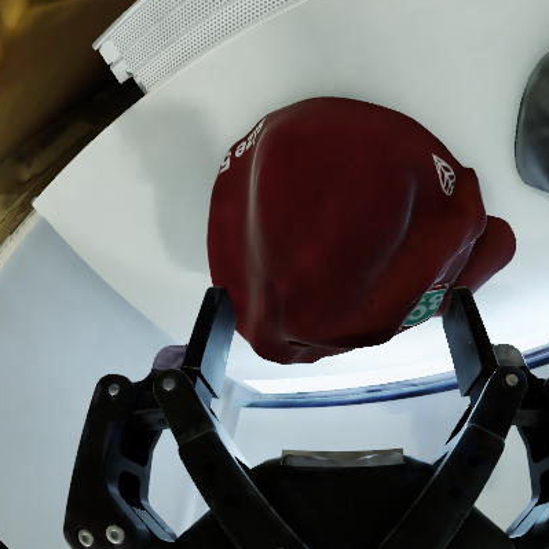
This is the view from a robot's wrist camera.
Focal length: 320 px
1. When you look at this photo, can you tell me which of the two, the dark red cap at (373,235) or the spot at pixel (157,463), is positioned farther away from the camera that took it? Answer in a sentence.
The spot at pixel (157,463) is deeper.
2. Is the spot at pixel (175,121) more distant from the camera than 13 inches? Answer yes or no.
No.
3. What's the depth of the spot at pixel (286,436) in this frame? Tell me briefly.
Approximately 17.9 inches.
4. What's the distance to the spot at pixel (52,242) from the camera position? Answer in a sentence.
Its depth is about 13.0 inches.
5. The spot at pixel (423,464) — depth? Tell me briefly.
About 2.6 inches.
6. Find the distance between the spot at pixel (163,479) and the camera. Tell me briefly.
Roughly 15.1 inches.
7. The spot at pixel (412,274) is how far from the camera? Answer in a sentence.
I'd say 6.2 inches.
